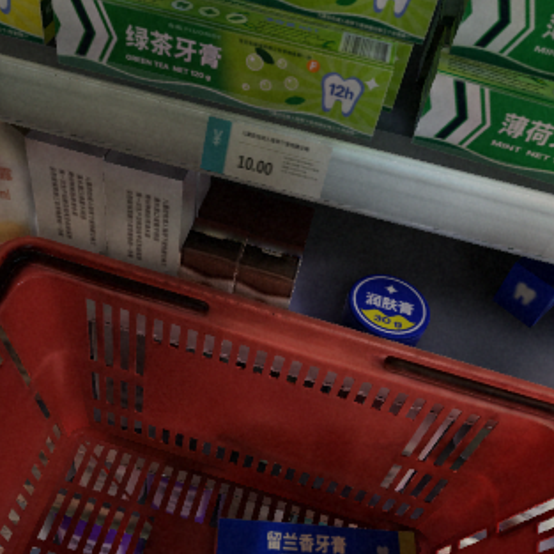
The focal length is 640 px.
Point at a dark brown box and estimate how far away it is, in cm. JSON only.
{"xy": [209, 245], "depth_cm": 50.0}
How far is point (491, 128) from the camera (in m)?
0.34
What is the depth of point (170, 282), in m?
0.50
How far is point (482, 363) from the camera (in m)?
0.53
